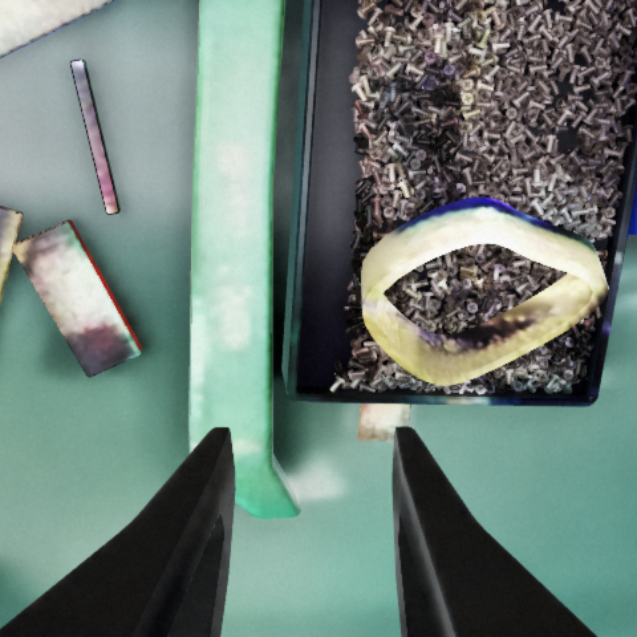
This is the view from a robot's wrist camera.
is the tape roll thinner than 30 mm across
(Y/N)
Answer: N
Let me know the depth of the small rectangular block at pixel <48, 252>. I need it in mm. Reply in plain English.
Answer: The estimated depth of the small rectangular block at pixel <48, 252> from the camera is 226 mm.
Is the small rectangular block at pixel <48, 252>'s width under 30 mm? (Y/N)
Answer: Y
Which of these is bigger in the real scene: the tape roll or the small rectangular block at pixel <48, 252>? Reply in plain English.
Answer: Judging true size, the larger of the tape roll and the small rectangular block at pixel <48, 252> is the tape roll.
